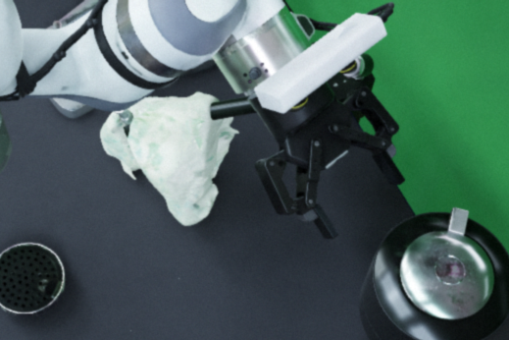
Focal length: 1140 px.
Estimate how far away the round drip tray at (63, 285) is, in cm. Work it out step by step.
Actual size ~ 9.3 cm
Edges: (26, 242), (26, 317)
Apparent size = 317 - 242 = 75 px
Depth = focal length * actual size / apparent size = 1140 * 9.3 / 75 = 141.4 cm
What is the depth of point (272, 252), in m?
1.422
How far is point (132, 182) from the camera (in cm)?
145.7
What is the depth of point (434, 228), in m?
1.112
